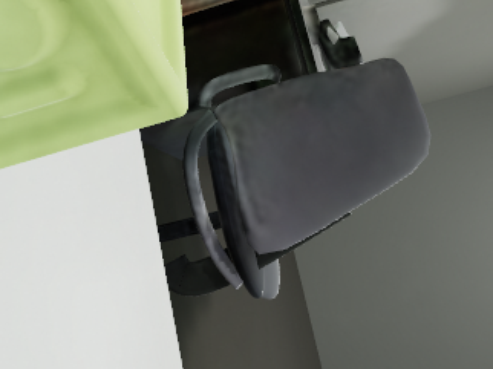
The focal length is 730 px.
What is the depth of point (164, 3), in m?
0.13
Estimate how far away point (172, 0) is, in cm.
13.6
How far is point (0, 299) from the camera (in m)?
0.24
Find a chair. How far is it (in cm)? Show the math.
Location: (264, 196)
Edge pixels: (185, 185), (410, 174)
Apparent size = √((410 − 185)² + (185 − 174)²) = 225 px
Actual size ≈ 51.0 cm
Depth = focal length × actual size ÷ apparent size = 730 × 51.0 ÷ 225 = 165.5 cm
